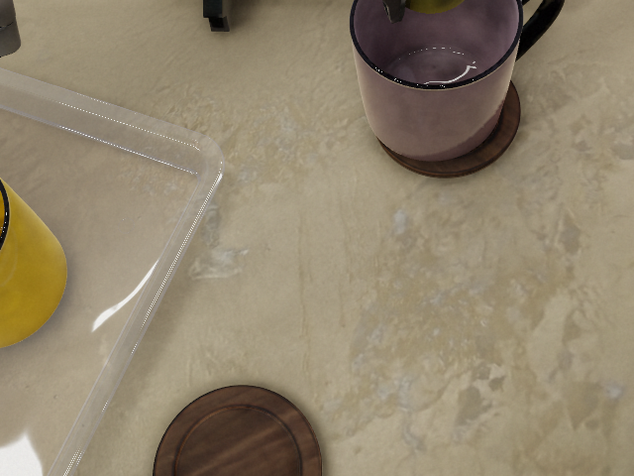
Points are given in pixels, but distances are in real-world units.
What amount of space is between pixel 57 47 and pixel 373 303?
29.0 centimetres

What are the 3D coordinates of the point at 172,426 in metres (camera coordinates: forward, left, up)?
(0.436, 0.079, -0.103)

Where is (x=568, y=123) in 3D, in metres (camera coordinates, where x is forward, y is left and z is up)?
(0.488, -0.153, 0.070)

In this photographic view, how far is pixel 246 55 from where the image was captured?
21.09 inches

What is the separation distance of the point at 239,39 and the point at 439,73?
0.140 metres

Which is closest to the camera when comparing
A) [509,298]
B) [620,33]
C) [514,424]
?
[514,424]

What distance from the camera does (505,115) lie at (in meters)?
0.488

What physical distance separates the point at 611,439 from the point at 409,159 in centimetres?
19.3

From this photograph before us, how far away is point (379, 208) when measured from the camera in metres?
0.480

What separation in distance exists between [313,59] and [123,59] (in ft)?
0.430

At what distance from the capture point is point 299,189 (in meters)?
0.492

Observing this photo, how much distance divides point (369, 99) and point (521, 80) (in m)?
0.116

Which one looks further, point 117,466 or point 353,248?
point 353,248

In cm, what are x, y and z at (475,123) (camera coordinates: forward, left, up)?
(44.3, -8.7, 6.3)

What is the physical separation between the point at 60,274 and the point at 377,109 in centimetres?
20.7

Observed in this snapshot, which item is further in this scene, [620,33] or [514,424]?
[620,33]

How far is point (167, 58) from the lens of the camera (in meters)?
0.542

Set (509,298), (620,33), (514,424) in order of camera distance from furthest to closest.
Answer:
(620,33)
(509,298)
(514,424)

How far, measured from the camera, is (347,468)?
424mm

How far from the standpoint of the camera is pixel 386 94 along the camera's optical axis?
0.423 m

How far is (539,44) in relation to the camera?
0.513m

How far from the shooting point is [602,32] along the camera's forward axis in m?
0.511

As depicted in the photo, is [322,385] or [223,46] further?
[223,46]
